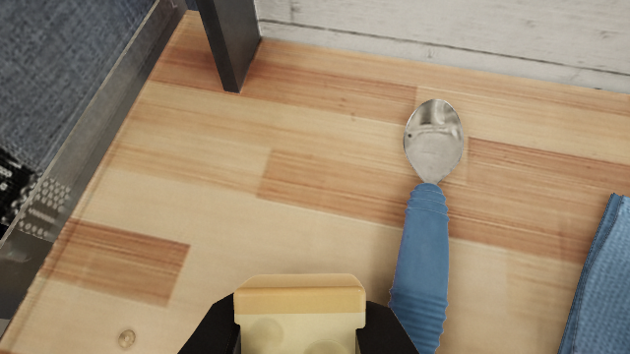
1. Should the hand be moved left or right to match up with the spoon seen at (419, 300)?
right
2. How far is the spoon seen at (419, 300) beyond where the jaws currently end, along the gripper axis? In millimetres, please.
21 millimetres
